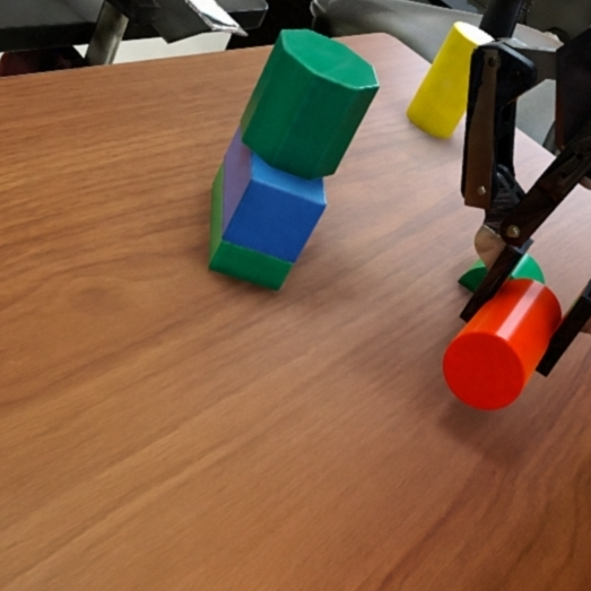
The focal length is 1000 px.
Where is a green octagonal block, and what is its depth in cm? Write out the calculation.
Pixel: (315, 125)
Endpoints: (275, 168), (338, 41)
Span in pixels = √((338 − 275)² + (168 − 41)²) = 142 px
Physical span ≈ 5.4 cm
Depth = focal length × physical span ÷ span in pixels = 1000 × 5.4 ÷ 142 = 38.0 cm
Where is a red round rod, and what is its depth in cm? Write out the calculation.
Pixel: (483, 348)
Endpoints: (472, 317), (535, 369)
Span in pixels = √((535 − 472)² + (369 − 317)²) = 82 px
Physical span ≈ 2.9 cm
Depth = focal length × physical span ÷ span in pixels = 1000 × 2.9 ÷ 82 = 35.4 cm
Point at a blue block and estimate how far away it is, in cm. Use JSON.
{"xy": [252, 209], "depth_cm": 35.8}
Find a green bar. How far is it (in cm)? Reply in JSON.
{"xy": [276, 270], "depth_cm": 37.6}
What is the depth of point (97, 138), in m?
0.406
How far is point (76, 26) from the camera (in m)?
0.568
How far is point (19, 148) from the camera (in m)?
0.375
